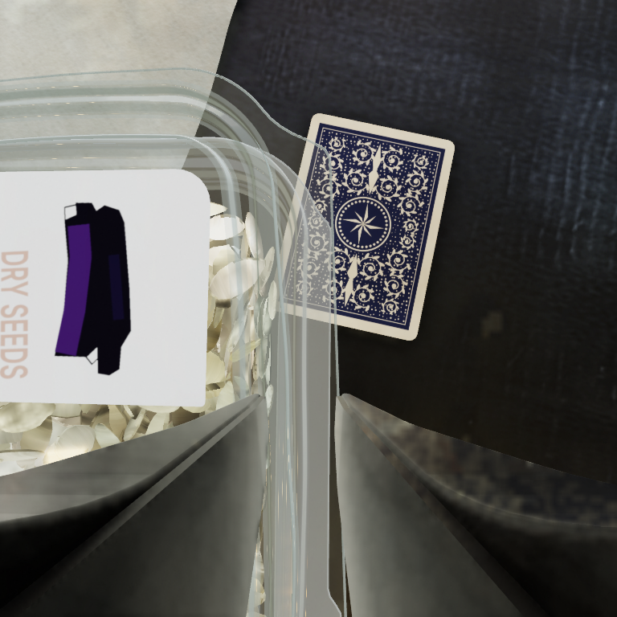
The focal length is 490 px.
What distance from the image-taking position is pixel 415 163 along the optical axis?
0.686 feet

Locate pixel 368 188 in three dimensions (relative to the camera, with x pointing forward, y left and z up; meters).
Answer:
(0.208, -0.025, 0.051)

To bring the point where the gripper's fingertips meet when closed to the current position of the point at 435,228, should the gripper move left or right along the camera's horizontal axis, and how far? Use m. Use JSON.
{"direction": "right", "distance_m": 0.056}

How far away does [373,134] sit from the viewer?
21.1cm

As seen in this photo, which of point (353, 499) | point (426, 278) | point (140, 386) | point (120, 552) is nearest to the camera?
point (120, 552)

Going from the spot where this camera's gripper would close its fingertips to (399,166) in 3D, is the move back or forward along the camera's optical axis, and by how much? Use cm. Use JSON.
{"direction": "forward", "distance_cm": 11.0}

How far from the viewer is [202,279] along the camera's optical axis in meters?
0.10

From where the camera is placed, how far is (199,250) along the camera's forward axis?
0.10 m

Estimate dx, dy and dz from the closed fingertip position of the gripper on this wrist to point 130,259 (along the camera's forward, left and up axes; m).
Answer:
(0.007, 0.036, 0.032)

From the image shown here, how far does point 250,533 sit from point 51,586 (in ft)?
0.20

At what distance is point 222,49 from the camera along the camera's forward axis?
215 millimetres

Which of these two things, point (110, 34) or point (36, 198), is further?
point (110, 34)

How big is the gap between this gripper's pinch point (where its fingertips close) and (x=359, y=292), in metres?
0.11

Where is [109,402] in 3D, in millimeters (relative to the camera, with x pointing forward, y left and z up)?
(104, 42, -20)

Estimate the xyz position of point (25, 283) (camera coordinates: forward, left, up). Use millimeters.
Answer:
(107, 62, 6)

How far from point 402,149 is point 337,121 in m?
0.03

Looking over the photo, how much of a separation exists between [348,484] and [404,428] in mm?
23

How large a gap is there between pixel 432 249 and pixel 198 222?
0.412 feet

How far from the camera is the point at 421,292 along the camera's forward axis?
8.00 inches

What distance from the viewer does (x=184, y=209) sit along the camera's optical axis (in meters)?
0.11

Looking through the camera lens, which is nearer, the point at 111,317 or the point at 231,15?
the point at 111,317

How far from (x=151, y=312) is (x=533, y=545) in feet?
0.31

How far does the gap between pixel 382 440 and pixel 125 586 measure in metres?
0.03

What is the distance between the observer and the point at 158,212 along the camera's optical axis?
10.6cm

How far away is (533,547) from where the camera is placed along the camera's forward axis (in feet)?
0.06

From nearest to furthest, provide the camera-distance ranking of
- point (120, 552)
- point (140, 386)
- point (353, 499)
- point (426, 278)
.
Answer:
point (120, 552)
point (353, 499)
point (140, 386)
point (426, 278)

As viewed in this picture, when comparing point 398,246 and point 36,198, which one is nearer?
point 36,198
